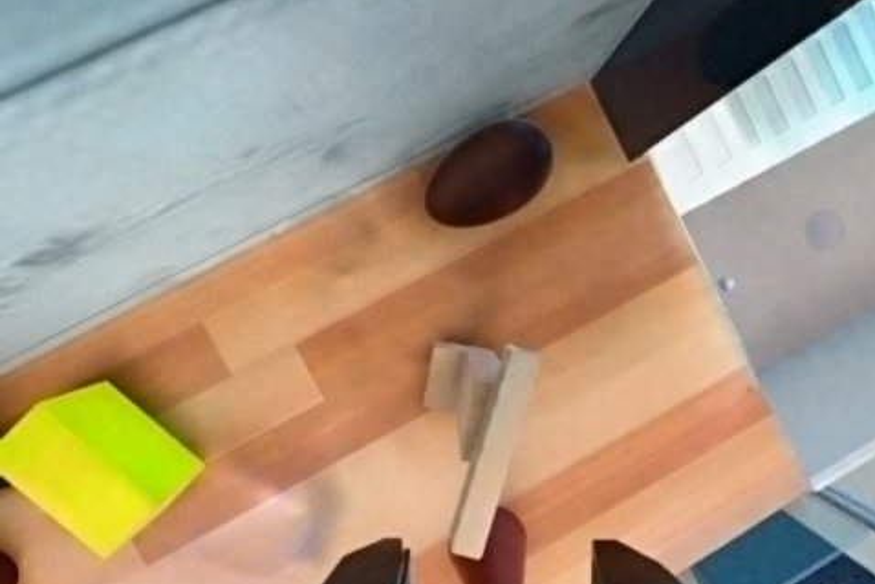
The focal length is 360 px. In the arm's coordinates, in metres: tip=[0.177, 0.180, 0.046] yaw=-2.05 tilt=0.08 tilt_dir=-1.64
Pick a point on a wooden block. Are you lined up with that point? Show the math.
Wooden block: at (449, 370)
Where the gripper would land: (472, 440)
Offset right in the image ≈ -0.007 m
Offset up in the image ≈ 0.012 m
Image right, in the arm's axes = (cos(yaw), sin(yaw)) = (cos(-2.05), sin(-2.05)) = (-0.461, -0.887)
Image up, in the arm's axes = (-sin(yaw), cos(yaw)) = (0.887, -0.461)
Move = offset right * image right + offset up * image up = -0.007 * (-0.461, -0.887) + 0.012 * (0.887, -0.461) = (0.014, 0.001) m
New position = tip + move = (0.177, 0.180) + (0.014, 0.001) = (0.191, 0.181) m
Length of the move = sqrt(0.014^2 + 0.001^2) = 0.014 m
Lined up (within 0.02 m)? 0.014 < 0.02, so yes
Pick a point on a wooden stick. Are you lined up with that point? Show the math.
Wooden stick: at (487, 480)
Where the gripper would land: (472, 440)
Offset right in the image ≈ 0.004 m
Offset up in the image ≈ -0.007 m
Image right, in the arm's axes = (cos(yaw), sin(yaw)) = (cos(-2.05), sin(-2.05)) = (-0.461, -0.887)
Image up, in the arm's axes = (-sin(yaw), cos(yaw)) = (0.887, -0.461)
Move = offset right * image right + offset up * image up = 0.004 * (-0.461, -0.887) + (-0.007) * (0.887, -0.461) = (-0.008, 0.000) m
New position = tip + move = (0.177, 0.180) + (-0.008, 0.000) = (0.169, 0.180) m
Length of the move = sqrt((-0.008)^2 + 0.000^2) = 0.008 m
Lined up (within 0.02 m)? 0.008 < 0.02, so yes
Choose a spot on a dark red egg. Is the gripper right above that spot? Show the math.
Dark red egg: at (471, 178)
Where the gripper would land: (472, 440)
Offset right in the image ≈ 0.001 m
Offset up in the image ≈ 0.093 m
Image right, in the arm's axes = (cos(yaw), sin(yaw)) = (cos(-2.05), sin(-2.05)) = (-0.461, -0.887)
Image up, in the arm's axes = (-sin(yaw), cos(yaw)) = (0.887, -0.461)
Move = offset right * image right + offset up * image up = 0.001 * (-0.461, -0.887) + 0.093 * (0.887, -0.461) = (0.082, -0.044) m
New position = tip + move = (0.177, 0.180) + (0.082, -0.044) = (0.259, 0.136) m
Length of the move = sqrt(0.082^2 + (-0.044)^2) = 0.093 m
Lined up (within 0.02 m)? 0.093 >= 0.02, so no
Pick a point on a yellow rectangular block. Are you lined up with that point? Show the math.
Yellow rectangular block: at (107, 458)
Where the gripper would land: (472, 440)
Offset right in the image ≈ -0.139 m
Offset up in the image ≈ -0.015 m
Image right, in the arm's axes = (cos(yaw), sin(yaw)) = (cos(-2.05), sin(-2.05)) = (-0.461, -0.887)
Image up, in the arm's axes = (-sin(yaw), cos(yaw)) = (0.887, -0.461)
Move = offset right * image right + offset up * image up = -0.139 * (-0.461, -0.887) + (-0.015) * (0.887, -0.461) = (0.051, 0.130) m
New position = tip + move = (0.177, 0.180) + (0.051, 0.130) = (0.228, 0.310) m
Length of the move = sqrt(0.051^2 + 0.130^2) = 0.140 m
Lined up (within 0.02 m)? 0.140 >= 0.02, so no
